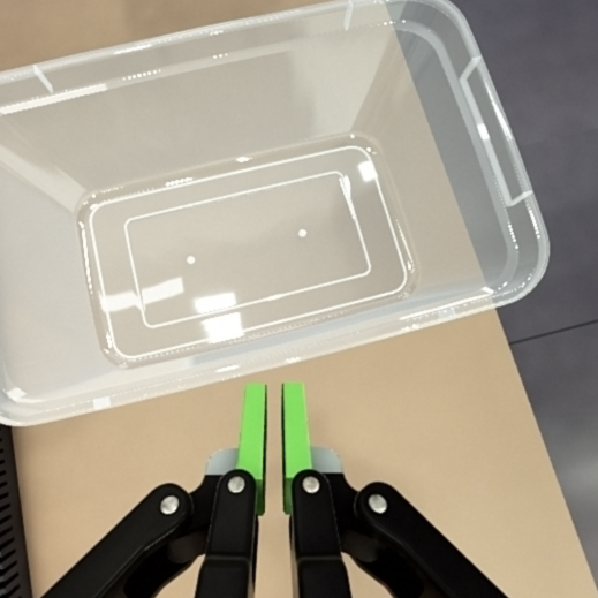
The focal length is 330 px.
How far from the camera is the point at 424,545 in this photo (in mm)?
81

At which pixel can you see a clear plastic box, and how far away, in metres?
(350, 110), 0.295 metres

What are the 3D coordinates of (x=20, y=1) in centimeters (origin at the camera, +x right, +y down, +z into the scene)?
(-27.5, -28.9, 32.8)

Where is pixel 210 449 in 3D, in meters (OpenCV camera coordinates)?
(-0.073, 0.124, 0.254)

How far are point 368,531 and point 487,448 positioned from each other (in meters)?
0.239

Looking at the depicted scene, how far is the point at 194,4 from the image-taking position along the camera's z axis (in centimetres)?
34.3

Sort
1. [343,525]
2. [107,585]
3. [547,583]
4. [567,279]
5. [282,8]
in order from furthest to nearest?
1. [567,279]
2. [282,8]
3. [547,583]
4. [343,525]
5. [107,585]

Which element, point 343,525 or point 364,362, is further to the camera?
point 364,362

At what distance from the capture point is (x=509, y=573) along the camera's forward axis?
10.02 inches

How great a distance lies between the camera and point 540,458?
0.276m

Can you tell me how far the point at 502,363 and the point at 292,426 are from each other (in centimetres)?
24.9

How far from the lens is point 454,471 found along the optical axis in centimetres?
26.8

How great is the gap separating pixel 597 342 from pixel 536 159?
73.6cm

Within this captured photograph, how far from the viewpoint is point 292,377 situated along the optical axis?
27.2cm

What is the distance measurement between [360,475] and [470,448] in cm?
9.4

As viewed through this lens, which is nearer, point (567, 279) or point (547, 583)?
point (547, 583)

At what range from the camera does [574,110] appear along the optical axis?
1.486m

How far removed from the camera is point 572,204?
1.393 metres
